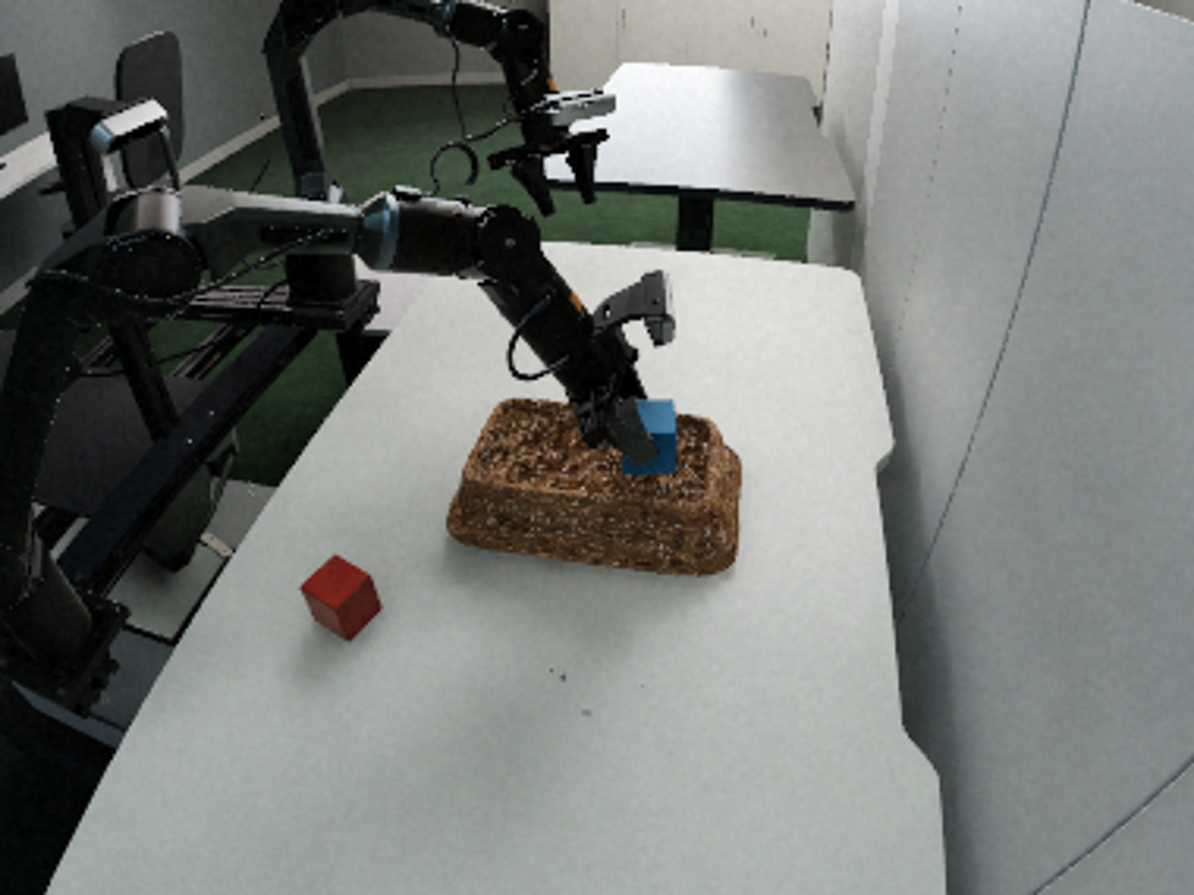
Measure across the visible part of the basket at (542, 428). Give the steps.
Actual size ≈ 27.5 cm
Opposite edges: (465, 467), (737, 501)
Apparent size = sqrt((737 - 465)^2 + (501 - 467)^2) = 274 px
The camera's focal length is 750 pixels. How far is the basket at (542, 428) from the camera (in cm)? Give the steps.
Distance from the camera = focal length * actual size / apparent size = 750 * 27.5 / 274 = 75.3 cm
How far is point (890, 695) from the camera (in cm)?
60.7
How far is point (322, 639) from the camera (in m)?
0.64
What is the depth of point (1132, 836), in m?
0.30
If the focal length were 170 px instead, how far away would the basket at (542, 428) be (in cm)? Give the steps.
Distance from the camera = focal length * actual size / apparent size = 170 * 27.5 / 274 = 17.1 cm
